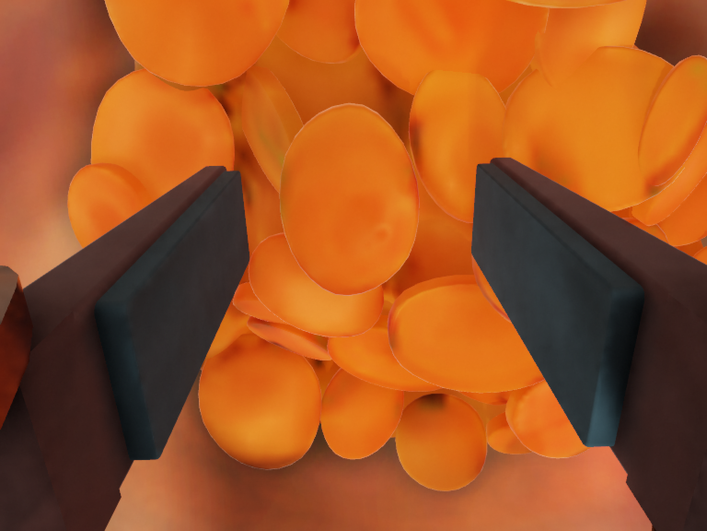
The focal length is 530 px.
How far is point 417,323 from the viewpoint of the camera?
13.4 cm

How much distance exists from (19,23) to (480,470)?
177 mm

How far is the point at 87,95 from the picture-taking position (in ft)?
0.500

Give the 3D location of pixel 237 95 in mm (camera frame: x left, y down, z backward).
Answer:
(32, -47, -146)

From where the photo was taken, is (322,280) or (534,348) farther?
(322,280)

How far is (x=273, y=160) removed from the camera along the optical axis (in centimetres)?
13.9

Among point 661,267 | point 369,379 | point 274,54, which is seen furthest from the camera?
point 369,379

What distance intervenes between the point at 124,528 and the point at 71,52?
129 mm

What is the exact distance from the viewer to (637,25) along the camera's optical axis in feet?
0.416

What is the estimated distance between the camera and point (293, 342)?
6.40 inches

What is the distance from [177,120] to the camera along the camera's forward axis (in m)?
0.144

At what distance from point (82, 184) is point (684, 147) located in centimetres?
15.4

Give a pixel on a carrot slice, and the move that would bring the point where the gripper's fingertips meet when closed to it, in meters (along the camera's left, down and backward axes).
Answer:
(343, 253), offset (0.004, 0.008, -0.016)

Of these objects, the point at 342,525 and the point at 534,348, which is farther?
the point at 342,525

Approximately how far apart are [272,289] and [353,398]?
0.182 feet

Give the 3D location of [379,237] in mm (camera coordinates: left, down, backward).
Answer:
(-6, -7, -125)

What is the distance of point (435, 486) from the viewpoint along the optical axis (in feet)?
0.565

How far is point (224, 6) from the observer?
127 mm
